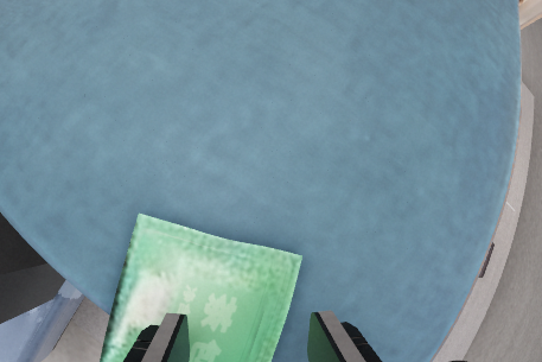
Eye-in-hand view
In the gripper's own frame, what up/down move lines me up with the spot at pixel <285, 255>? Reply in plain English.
It's 1.4cm up in the gripper's frame.
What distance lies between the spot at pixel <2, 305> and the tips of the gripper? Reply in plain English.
43.8cm.
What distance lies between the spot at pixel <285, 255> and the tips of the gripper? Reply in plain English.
6.1cm.
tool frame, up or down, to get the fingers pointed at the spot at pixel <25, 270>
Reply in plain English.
You'd move down.
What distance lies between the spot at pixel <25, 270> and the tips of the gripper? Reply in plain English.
39.6cm.
